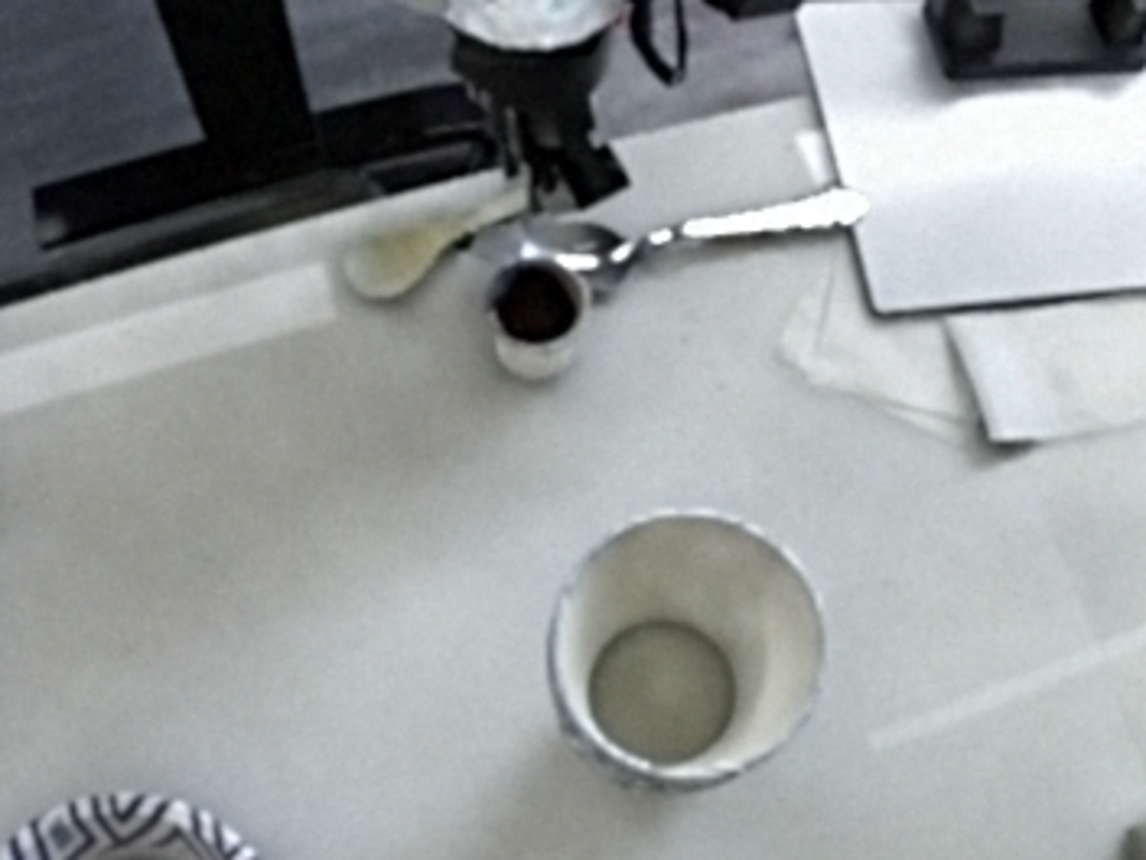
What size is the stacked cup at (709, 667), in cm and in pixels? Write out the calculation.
True size ~ 8.8 cm
Opposite edges: (589, 547), (784, 742)
Size in pixels = sqrt((784 - 589)**2 + (742 - 547)**2) = 276 px
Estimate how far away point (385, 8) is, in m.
1.788
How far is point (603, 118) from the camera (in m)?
1.719
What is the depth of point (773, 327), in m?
0.645
